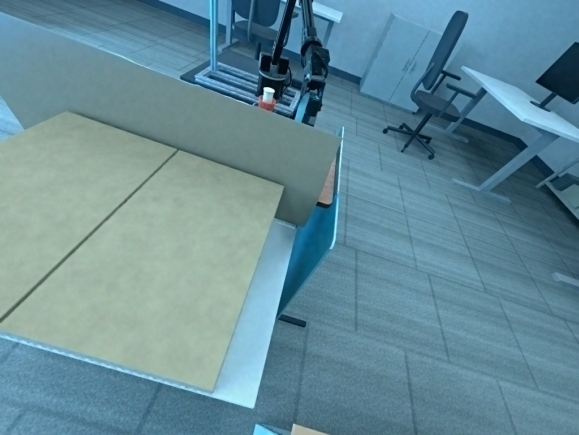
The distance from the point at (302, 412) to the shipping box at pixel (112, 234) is 92.2 cm.
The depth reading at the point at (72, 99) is 46.6 cm.
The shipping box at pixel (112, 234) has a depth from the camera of 33.9 cm.
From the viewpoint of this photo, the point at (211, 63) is 84.9 cm away.
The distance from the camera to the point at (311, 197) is 52.9 cm.
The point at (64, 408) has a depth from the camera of 69.2 cm.
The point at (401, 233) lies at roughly 160.2 cm from the camera.
